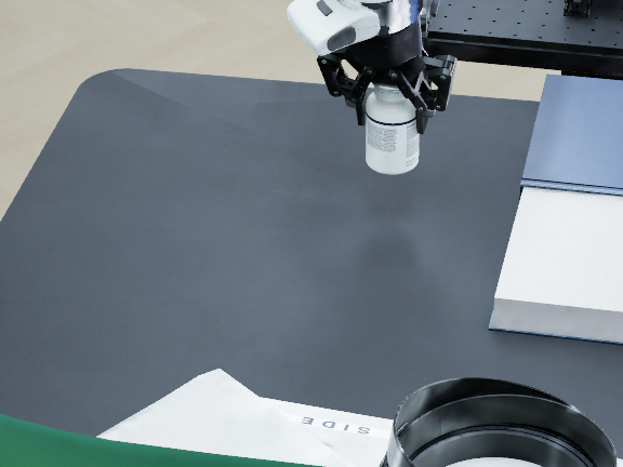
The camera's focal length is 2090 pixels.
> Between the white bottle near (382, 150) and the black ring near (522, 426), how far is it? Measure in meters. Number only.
0.46
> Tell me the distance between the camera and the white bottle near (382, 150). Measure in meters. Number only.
2.18
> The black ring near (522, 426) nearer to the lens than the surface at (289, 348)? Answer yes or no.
yes
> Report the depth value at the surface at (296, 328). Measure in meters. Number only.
2.12
